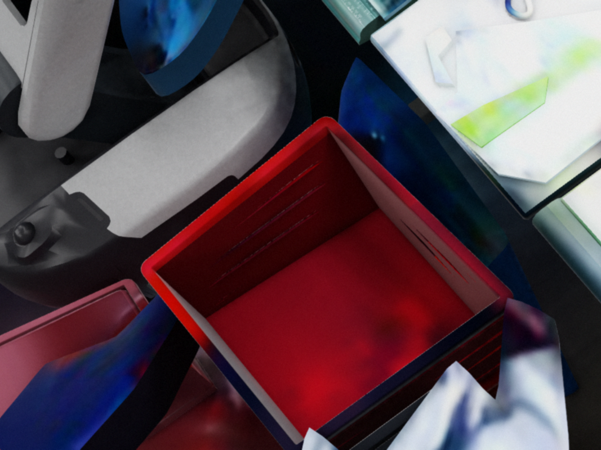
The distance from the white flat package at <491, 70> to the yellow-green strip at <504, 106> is six centimetres.
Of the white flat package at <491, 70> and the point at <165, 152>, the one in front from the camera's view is the white flat package at <491, 70>.
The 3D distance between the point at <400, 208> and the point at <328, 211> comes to nineteen centimetres.
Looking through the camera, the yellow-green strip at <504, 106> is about one hundred eighty-six centimetres away.
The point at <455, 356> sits two hundred centimetres from the camera.
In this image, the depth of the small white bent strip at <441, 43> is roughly one hundred ninety-two centimetres.
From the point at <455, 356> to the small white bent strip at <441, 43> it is forty-seven centimetres.
